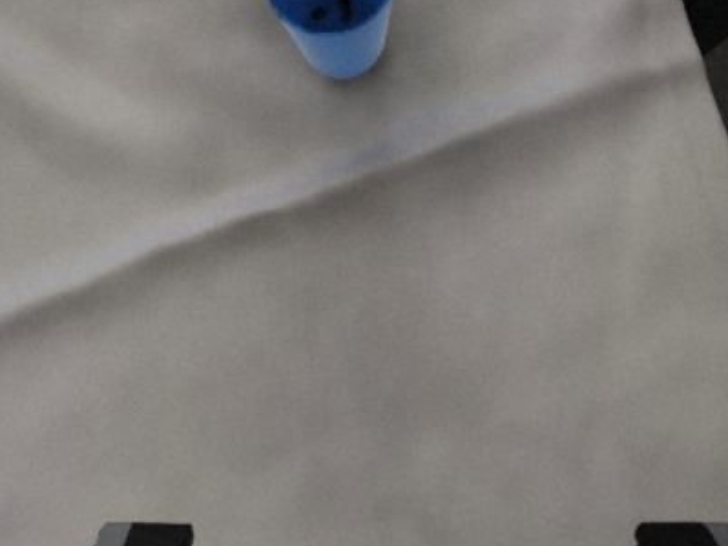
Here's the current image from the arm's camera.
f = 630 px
> How far away from the viewer does pixel column 150, row 508 sit? Answer in a sentence.
Pixel column 150, row 508 has a depth from the camera of 0.381 meters.
> Does reaching pixel column 276, row 108 mean moving the hand left or right? Answer in a sentence.
Pixel column 276, row 108 lies to the gripper's left.
> How far off are the gripper fingertips from pixel column 177, row 137? Reply in plain English.
Straight-line range from the fingertips to pixel column 177, row 137: 0.320 meters.
> From the fingertips, how far forward (along the gripper axis) is pixel column 276, row 108? Answer in a sentence.
The approach depth from the fingertips to pixel column 276, row 108 is about 0.303 meters.
